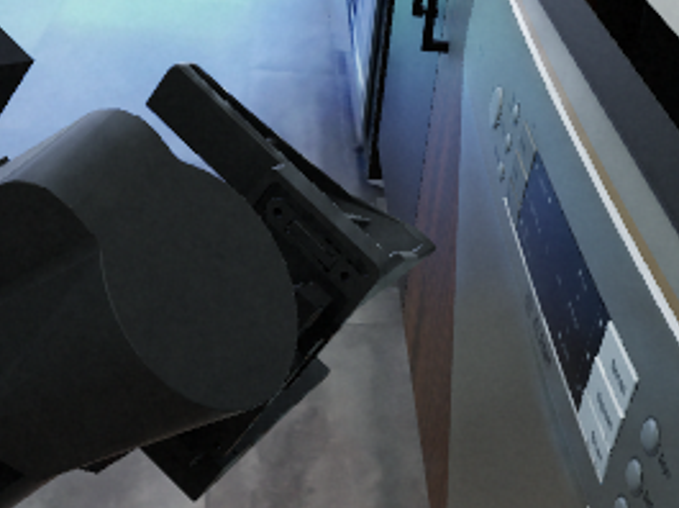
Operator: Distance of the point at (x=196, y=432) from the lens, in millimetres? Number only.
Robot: 350
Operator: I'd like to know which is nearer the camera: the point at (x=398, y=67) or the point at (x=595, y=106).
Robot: point at (x=595, y=106)
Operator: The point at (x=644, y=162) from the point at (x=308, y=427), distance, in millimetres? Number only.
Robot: 1064
